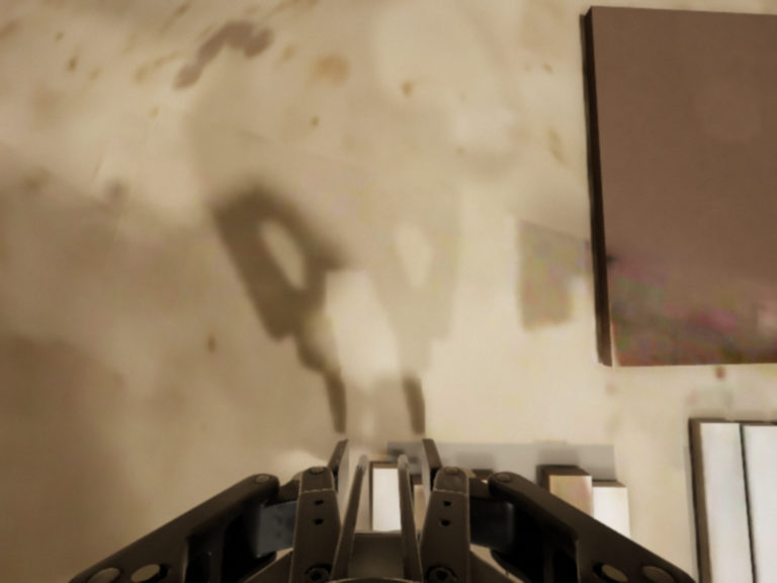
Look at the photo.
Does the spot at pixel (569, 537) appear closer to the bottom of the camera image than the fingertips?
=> yes
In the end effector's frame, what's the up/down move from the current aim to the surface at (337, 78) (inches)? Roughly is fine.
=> 9 inches up
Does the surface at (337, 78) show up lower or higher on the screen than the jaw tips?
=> higher
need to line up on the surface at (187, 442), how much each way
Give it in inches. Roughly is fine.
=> 4 inches left, 0 inches up
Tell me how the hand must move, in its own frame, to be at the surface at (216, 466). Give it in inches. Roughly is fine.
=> 4 inches left, 0 inches down, 1 inch forward
